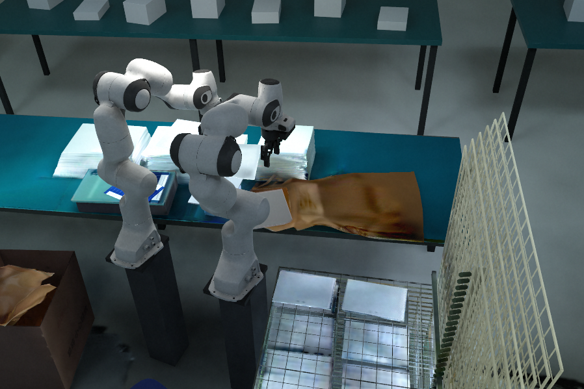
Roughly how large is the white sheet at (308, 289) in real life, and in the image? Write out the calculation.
Actual size ~ 23.2 cm
Edge pixels: (276, 285), (333, 293)
Size in pixels = sqrt((333 - 276)**2 + (293 - 285)**2) = 58 px
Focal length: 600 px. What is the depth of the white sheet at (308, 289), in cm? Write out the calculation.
Depth = focal length * actual size / size in pixels = 600 * 23.2 / 58 = 240.0 cm
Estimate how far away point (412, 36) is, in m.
3.73
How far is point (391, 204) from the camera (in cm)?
252.7
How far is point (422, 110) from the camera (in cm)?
401.5
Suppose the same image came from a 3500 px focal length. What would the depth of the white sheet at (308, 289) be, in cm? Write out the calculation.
Depth = focal length * actual size / size in pixels = 3500 * 23.2 / 58 = 1400.0 cm
